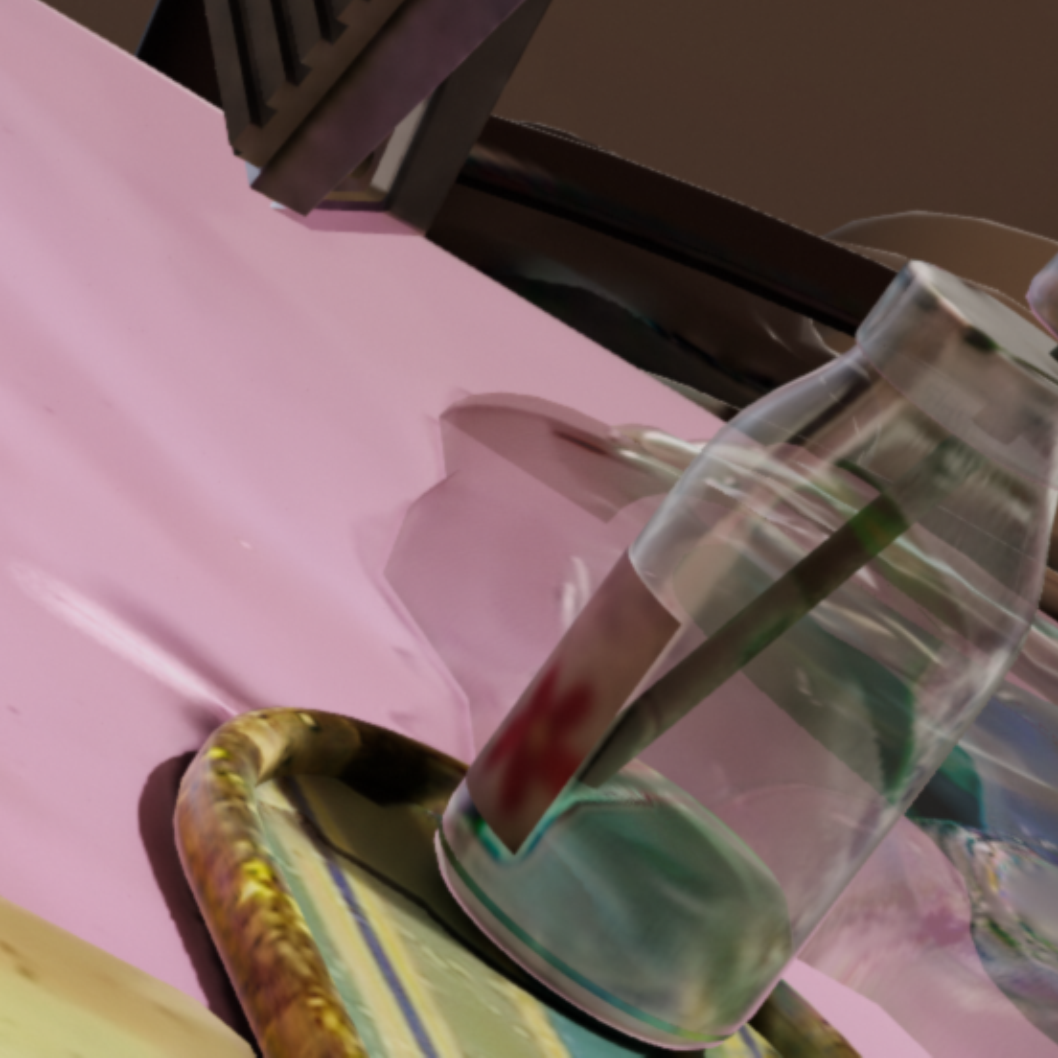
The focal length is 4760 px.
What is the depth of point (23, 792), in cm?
55.4
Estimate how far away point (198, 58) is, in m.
1.12
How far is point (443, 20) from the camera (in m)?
0.33
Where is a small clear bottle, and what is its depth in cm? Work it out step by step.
Pixel: (915, 579)
Endpoints: (540, 981), (1032, 323)
Span in the image = √((1032 - 540)² + (981 - 323)²) = 822 px
Actual span ≈ 10.0 cm
Distance = focal length × actual span / span in the image = 4760 × 10.0 / 822 = 57.9 cm
